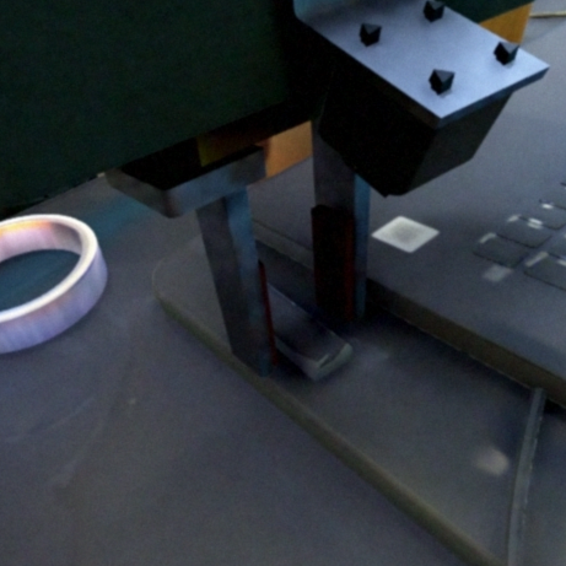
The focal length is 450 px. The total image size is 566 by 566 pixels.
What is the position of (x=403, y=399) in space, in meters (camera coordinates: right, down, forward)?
(0.038, 0.039, 0.151)

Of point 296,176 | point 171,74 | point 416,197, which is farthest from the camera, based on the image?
point 296,176

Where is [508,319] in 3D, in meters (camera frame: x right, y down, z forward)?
(0.070, 0.014, 0.158)

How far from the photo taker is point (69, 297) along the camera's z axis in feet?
0.67

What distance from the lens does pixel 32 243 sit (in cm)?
25.7

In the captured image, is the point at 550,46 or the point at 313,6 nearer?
the point at 313,6

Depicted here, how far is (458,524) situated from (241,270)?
89 mm

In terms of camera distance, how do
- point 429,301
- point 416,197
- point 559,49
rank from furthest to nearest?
1. point 559,49
2. point 416,197
3. point 429,301

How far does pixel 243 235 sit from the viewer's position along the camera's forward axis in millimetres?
121

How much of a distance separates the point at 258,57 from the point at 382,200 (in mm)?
135

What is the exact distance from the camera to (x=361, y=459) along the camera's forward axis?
0.14 m

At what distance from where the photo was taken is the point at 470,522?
0.393ft

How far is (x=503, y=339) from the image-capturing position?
0.15 metres

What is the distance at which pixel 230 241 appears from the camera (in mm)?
120

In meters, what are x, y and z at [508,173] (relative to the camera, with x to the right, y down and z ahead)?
(0.098, -0.045, 0.232)

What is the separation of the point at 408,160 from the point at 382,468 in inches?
3.47

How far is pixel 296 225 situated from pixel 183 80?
4.91 inches

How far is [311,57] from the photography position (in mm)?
100

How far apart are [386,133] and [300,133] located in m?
0.21

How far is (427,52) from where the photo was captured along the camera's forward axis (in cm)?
8.8

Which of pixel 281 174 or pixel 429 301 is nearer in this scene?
pixel 429 301
